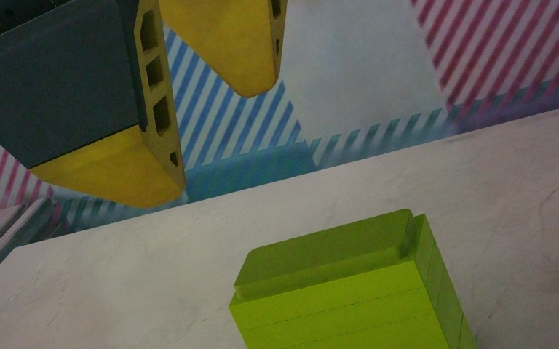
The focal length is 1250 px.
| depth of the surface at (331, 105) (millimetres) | 712 |
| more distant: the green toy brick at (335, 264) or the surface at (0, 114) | green toy brick at (335, 264) |
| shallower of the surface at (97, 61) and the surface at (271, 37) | surface at (97, 61) |
